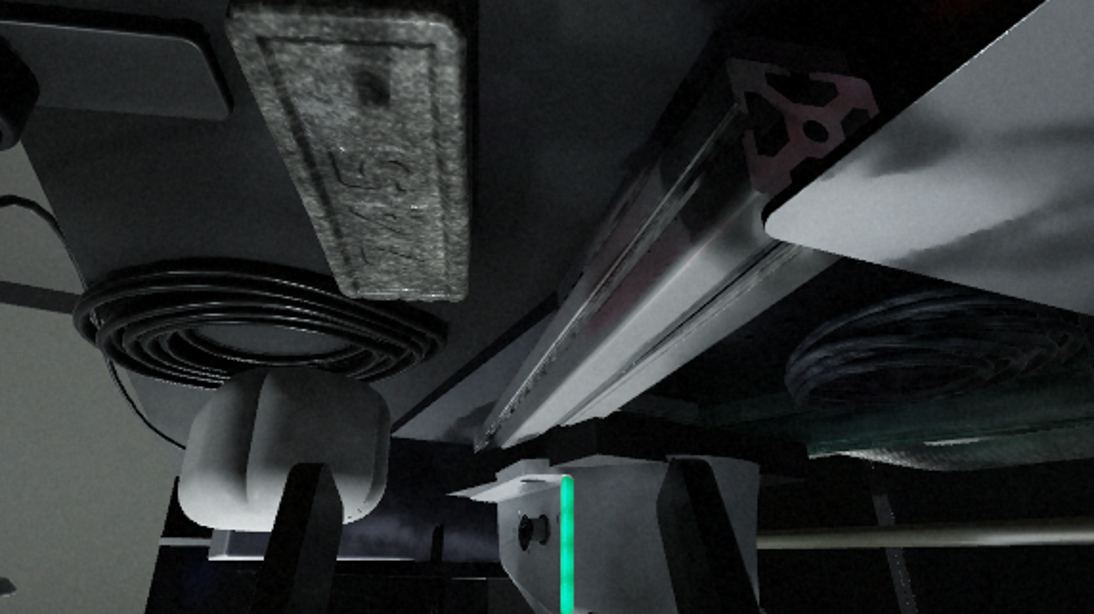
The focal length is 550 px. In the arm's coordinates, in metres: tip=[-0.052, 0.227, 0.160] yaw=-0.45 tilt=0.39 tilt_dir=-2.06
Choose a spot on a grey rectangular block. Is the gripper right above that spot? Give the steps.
Grey rectangular block: at (393, 108)
Where the gripper would land: (501, 88)
Offset right in the image ≈ -0.027 m
Offset up in the image ≈ 0.018 m (measured parallel to the ground, though from here the point appears below the landing spot)
Image right, in the arm's axes = (cos(yaw), sin(yaw)) = (cos(-0.45), sin(-0.45)) = (0.900, -0.435)
Image up, in the arm's axes = (-sin(yaw), cos(yaw)) = (0.435, 0.900)
Move = offset right * image right + offset up * image up = -0.027 * (0.900, -0.435) + 0.018 * (0.435, 0.900) = (-0.016, 0.028) m
Target = tip + move = (-0.052, 0.227) + (-0.016, 0.028) = (-0.068, 0.255) m
Length of the move = sqrt((-0.016)^2 + 0.028^2) = 0.032 m
Lined up (within 0.02 m)? 0.032 >= 0.02, so no
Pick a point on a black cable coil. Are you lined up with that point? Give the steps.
Black cable coil: at (377, 362)
Where the gripper would land: (501, 88)
Offset right in the image ≈ -0.070 m
Offset up in the image ≈ -0.186 m
Image right, in the arm's axes = (cos(yaw), sin(yaw)) = (cos(-0.45), sin(-0.45)) = (0.900, -0.435)
Image up, in the arm's axes = (-sin(yaw), cos(yaw)) = (0.435, 0.900)
Move = offset right * image right + offset up * image up = -0.070 * (0.900, -0.435) + (-0.186) * (0.435, 0.900) = (-0.144, -0.137) m
Target = tip + move = (-0.052, 0.227) + (-0.144, -0.137) = (-0.196, 0.090) m
Length of the move = sqrt((-0.144)^2 + (-0.137)^2) = 0.199 m
Lined up (within 0.02 m)? 0.199 >= 0.02, so no
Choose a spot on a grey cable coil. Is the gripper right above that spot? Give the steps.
Grey cable coil: at (821, 364)
Where the gripper would land: (501, 88)
Offset right in the image ≈ 0.159 m
Offset up in the image ≈ -0.139 m
Image right, in the arm's axes = (cos(yaw), sin(yaw)) = (cos(-0.45), sin(-0.45)) = (0.900, -0.435)
Image up, in the arm's axes = (-sin(yaw), cos(yaw)) = (0.435, 0.900)
Move = offset right * image right + offset up * image up = 0.159 * (0.900, -0.435) + (-0.139) * (0.435, 0.900) = (0.083, -0.194) m
Target = tip + move = (-0.052, 0.227) + (0.083, -0.194) = (0.031, 0.033) m
Length of the move = sqrt(0.083^2 + (-0.194)^2) = 0.211 m
Lined up (within 0.02 m)? 0.211 >= 0.02, so no
